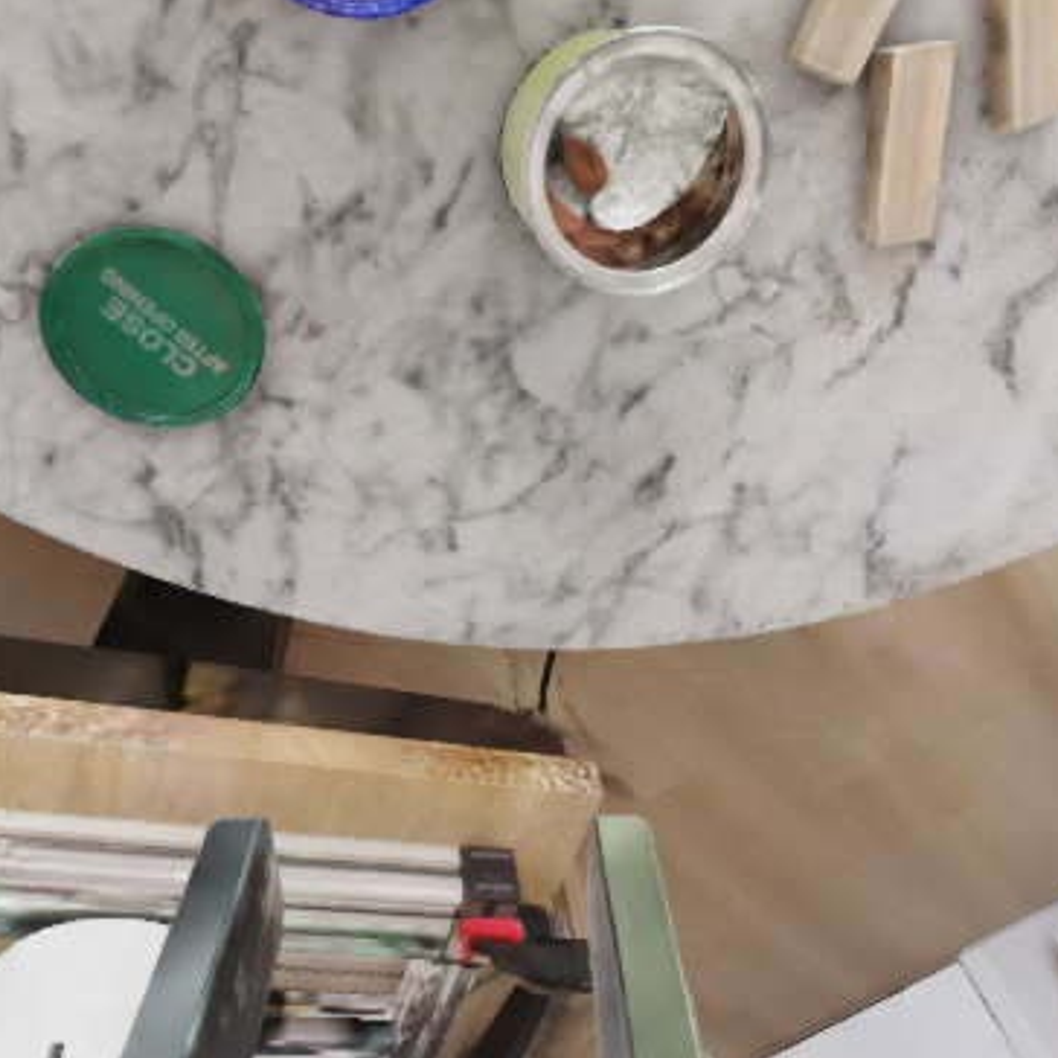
**Question:** For the can located at 600,88, is its width over 7cm? (yes/no)
**Answer:** yes

**Question:** closest to cam between the can located at 600,88 and the wooden block located at 893,103?
**Answer:** The can is the nearer one.

